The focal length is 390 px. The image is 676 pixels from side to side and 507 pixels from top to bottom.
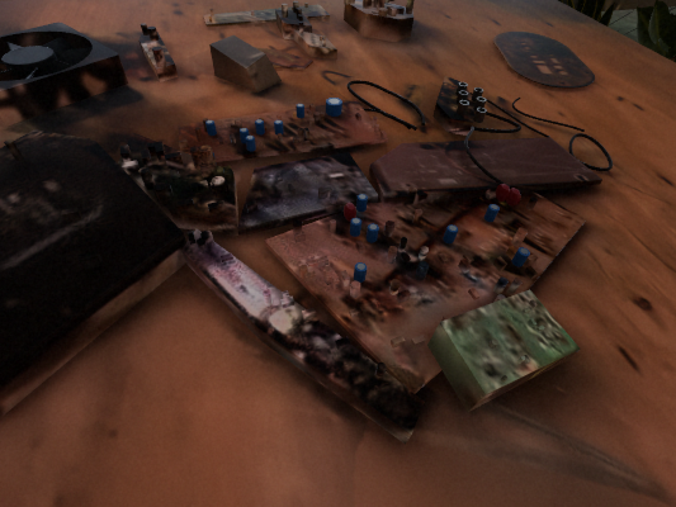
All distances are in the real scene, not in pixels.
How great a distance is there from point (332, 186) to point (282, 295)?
9.9cm

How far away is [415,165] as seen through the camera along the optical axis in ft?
0.91

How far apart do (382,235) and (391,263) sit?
0.02 metres

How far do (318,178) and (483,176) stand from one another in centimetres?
11.6

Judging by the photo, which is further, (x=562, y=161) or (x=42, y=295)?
(x=562, y=161)

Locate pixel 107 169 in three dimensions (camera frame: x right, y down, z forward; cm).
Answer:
(-14.4, -5.3, 24.0)

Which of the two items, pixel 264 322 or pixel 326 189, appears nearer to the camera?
pixel 264 322

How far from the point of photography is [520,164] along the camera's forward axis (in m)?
0.29

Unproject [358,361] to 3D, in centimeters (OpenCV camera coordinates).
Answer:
(0.9, 4.8, 17.2)

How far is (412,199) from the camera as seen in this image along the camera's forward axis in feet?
0.83

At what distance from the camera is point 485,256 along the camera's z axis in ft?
0.76

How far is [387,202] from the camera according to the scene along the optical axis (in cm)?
25.2

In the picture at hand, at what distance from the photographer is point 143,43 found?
1.270ft

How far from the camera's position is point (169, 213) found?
233mm

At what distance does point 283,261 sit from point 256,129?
0.13 meters

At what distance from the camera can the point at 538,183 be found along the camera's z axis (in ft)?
0.89

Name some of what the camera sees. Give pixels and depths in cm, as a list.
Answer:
- dark grey circuit board (313, 183): 26.3 cm
- small green block (478, 359): 16.4 cm
- black fan (55, 76): 30.9 cm
- brown circuit board (293, 134): 30.7 cm
- reddish-brown slab (438, 180): 26.6 cm
